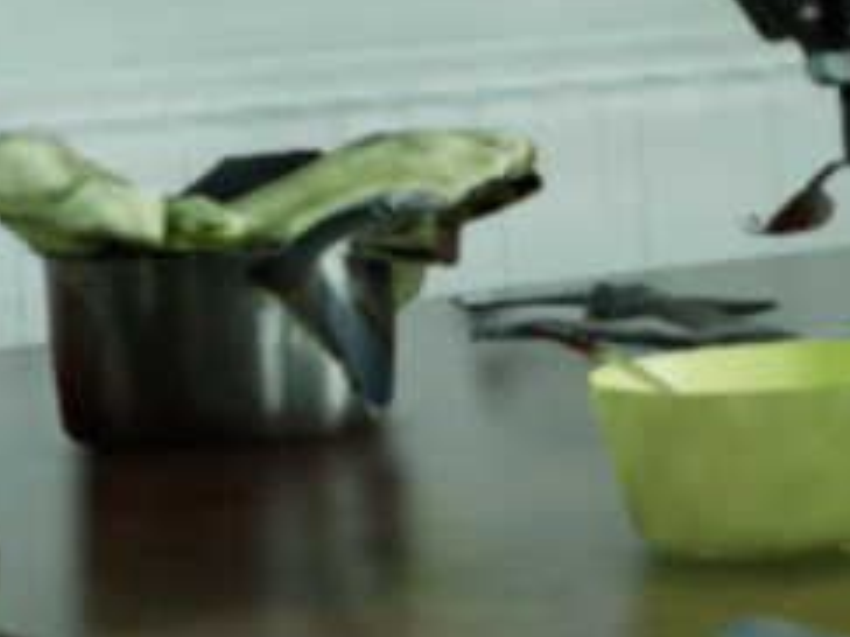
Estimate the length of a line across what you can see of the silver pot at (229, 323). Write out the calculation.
Actual span ≈ 13.6 cm
Edge pixels: (52, 368), (395, 305)
Span in pixels = √((395 − 52)² + (368 − 305)²) = 349 px
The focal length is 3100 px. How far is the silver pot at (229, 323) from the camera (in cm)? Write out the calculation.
Depth = focal length × actual span / span in pixels = 3100 × 13.6 / 349 = 120.8 cm
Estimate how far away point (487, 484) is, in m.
1.07
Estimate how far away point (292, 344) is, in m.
1.20
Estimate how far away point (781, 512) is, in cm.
88.6
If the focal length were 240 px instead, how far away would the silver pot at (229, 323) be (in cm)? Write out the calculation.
Depth = focal length × actual span / span in pixels = 240 × 13.6 / 349 = 9.4 cm
